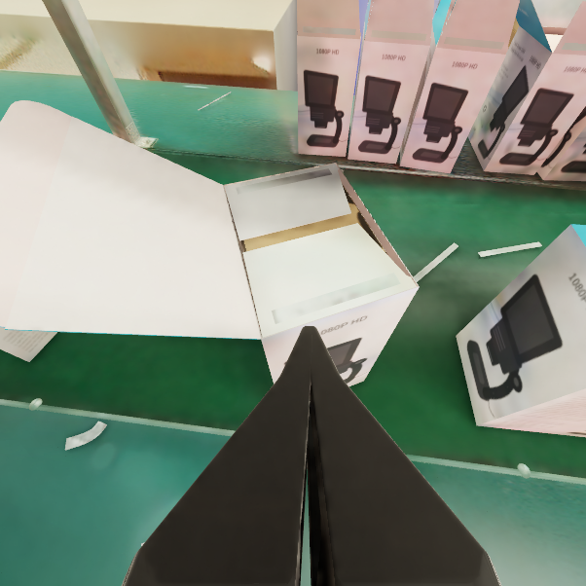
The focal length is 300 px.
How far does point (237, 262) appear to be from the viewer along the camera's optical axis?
20.7 centimetres

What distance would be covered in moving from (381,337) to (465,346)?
20.2 cm

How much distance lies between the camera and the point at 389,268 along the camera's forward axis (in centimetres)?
20.4

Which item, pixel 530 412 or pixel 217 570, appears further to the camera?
pixel 530 412

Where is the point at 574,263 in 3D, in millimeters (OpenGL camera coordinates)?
(224, 28, -215)

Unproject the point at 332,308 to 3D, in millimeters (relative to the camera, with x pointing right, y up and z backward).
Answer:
(28, -4, -192)

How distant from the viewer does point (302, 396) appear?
7.1 cm

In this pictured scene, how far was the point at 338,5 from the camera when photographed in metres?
0.362

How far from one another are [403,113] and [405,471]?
0.619 m

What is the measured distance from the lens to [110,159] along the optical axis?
0.178 metres

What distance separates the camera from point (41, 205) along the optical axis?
0.136 metres

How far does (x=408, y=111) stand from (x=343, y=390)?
1.976ft

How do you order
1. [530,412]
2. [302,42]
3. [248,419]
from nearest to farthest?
[248,419]
[530,412]
[302,42]

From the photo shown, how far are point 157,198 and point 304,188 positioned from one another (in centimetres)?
11.9

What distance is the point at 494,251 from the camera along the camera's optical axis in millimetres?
483

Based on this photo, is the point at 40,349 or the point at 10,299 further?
the point at 40,349

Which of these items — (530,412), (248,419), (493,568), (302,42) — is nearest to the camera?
(493,568)

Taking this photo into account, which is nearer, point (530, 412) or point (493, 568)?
point (493, 568)

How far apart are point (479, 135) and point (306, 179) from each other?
60.2 cm

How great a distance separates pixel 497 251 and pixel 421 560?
574mm

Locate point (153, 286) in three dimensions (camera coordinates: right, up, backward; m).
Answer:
(-0.067, 0.008, -0.154)

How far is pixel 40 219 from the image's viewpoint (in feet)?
0.436

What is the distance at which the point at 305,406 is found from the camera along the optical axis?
0.223 feet
